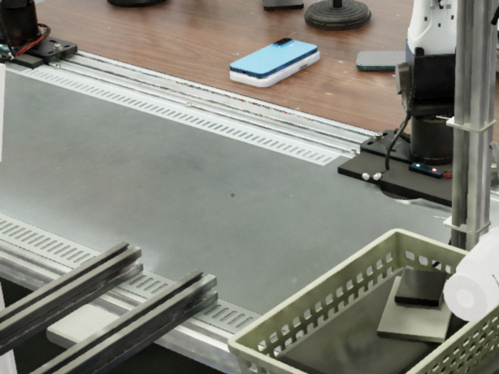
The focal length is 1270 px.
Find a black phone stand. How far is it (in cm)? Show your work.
Location: (344, 17)
Edges: (303, 15), (371, 15)
Size in the image = 371 - 303 = 68 px
True size ~ 11.4 cm
Depth = focal length * true size / size in the image = 1270 * 11.4 / 68 = 212.9 cm
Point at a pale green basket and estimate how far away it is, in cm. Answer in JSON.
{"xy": [357, 265], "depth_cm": 129.2}
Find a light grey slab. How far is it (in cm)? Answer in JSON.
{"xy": [396, 315], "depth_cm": 122.1}
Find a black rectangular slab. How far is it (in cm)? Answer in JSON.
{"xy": [430, 294], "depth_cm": 123.7}
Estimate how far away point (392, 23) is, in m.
2.129
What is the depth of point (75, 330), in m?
1.332
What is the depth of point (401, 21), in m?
2.138
